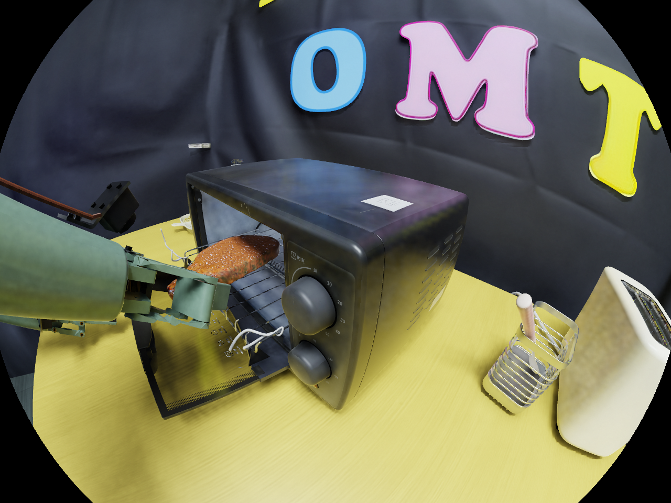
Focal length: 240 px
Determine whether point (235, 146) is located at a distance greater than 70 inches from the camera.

no

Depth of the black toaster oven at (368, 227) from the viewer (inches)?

5 inches

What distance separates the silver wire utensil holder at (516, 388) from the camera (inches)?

7 inches

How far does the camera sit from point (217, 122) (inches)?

37 inches

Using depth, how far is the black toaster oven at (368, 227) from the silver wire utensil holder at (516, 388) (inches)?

10 inches

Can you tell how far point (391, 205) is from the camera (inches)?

7 inches

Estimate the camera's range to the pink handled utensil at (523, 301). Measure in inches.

6 inches

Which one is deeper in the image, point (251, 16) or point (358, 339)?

point (251, 16)

